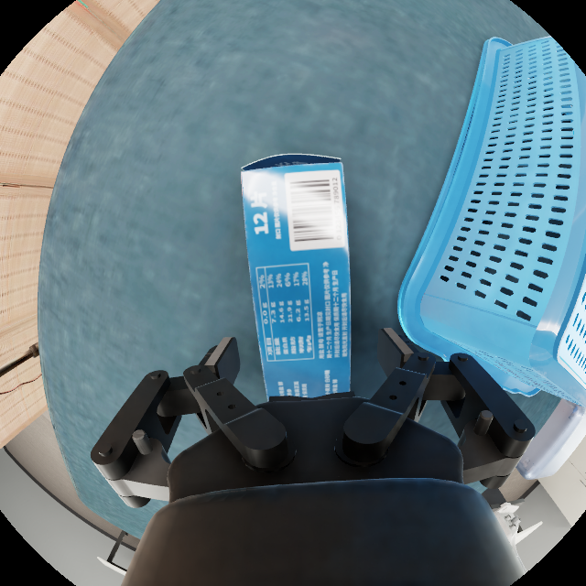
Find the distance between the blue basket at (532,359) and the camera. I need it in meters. About 0.078 meters.
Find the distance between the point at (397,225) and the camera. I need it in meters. About 0.159 meters.
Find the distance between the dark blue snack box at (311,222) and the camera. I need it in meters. About 0.111 meters.
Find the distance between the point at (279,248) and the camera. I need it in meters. About 0.114 meters.
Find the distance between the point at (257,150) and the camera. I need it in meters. About 0.149 meters.
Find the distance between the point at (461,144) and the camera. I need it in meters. About 0.135 meters.
